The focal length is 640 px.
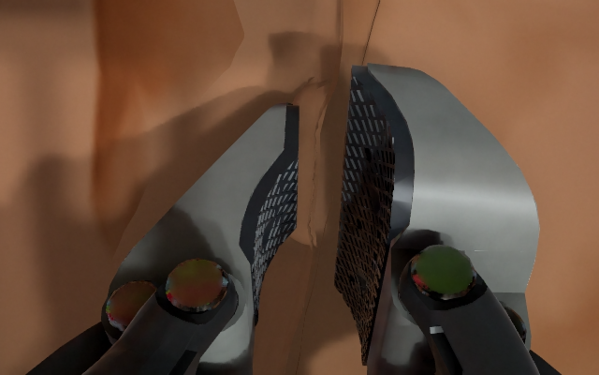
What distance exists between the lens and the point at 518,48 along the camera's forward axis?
0.417 feet

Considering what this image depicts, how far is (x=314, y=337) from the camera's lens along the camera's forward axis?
0.501 ft

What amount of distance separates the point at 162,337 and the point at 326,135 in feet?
0.226

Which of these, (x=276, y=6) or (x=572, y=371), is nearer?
(x=276, y=6)

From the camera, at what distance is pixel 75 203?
0.462ft

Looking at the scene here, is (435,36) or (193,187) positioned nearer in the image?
(193,187)

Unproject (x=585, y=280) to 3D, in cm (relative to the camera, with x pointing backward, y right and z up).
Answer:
(-14.6, 6.6, -2.1)

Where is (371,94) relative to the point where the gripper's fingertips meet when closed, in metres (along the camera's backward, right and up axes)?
(0.038, 0.006, -0.002)

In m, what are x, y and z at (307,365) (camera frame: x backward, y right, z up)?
(-0.156, 0.002, -0.043)

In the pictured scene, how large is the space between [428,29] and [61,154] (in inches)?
3.19

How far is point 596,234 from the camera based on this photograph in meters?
0.142

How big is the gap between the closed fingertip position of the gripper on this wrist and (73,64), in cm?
5.2

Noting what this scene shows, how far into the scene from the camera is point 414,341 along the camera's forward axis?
8.3 centimetres

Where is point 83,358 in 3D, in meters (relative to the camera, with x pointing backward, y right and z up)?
(-0.089, -0.030, -0.024)

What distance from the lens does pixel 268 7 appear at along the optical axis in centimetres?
12.5

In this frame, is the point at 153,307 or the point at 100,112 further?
the point at 100,112

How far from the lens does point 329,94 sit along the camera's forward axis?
0.402 ft

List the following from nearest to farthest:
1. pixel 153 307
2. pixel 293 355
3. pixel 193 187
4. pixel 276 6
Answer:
1. pixel 153 307
2. pixel 193 187
3. pixel 276 6
4. pixel 293 355

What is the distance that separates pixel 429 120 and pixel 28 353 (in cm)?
11.9

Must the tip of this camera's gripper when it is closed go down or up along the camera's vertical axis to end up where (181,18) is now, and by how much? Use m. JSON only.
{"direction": "up", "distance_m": 0.018}

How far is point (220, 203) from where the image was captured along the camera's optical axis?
0.331 ft

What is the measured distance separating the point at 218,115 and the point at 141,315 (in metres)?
0.062

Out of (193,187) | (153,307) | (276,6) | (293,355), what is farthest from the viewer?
(293,355)

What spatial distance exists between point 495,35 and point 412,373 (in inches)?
2.80

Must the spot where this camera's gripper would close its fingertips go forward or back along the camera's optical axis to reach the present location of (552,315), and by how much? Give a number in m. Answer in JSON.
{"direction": "forward", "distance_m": 0.021}

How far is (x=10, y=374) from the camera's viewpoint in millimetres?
158

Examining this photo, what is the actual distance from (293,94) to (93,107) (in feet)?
0.138
